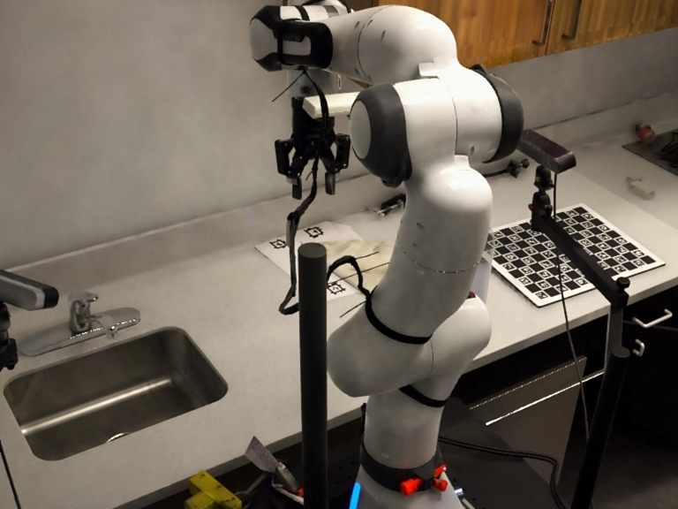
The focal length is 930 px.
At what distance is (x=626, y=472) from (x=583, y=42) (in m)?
1.428

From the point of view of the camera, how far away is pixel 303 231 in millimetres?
2295

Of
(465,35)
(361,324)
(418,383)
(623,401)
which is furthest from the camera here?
(623,401)

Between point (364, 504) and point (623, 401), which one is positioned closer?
point (364, 504)

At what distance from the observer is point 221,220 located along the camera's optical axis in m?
2.164

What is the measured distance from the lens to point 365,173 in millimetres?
2358

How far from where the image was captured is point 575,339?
2.120 meters

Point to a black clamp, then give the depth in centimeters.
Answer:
[400, 197], 242.0 centimeters

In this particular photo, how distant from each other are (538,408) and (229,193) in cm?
87.4

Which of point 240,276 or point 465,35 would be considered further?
point 240,276

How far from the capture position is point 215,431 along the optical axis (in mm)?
1697

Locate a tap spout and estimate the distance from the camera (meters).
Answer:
(109, 322), 1.720 meters

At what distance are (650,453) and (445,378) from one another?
1.868 meters

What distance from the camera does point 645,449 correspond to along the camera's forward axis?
2.929 m

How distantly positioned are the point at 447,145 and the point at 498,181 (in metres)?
1.507

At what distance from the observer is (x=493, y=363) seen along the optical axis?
78.11 inches

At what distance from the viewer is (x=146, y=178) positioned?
2.016 metres

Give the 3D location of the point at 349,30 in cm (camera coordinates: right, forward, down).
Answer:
(1.3, 123.0, -29.7)

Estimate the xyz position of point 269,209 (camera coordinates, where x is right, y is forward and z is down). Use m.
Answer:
(-0.167, 2.229, -0.107)
